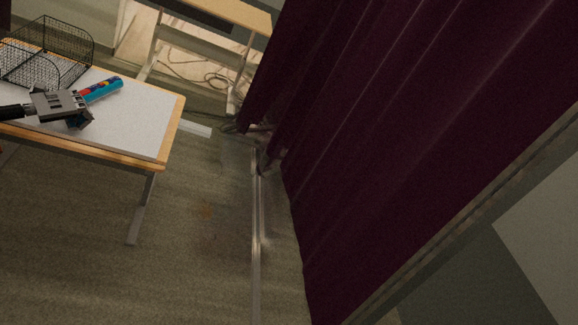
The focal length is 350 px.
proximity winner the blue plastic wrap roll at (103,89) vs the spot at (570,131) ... the spot at (570,131)
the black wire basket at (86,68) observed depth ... 1.6 meters
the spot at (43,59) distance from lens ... 1.5 meters
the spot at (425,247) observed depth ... 0.8 meters
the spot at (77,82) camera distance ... 1.5 meters
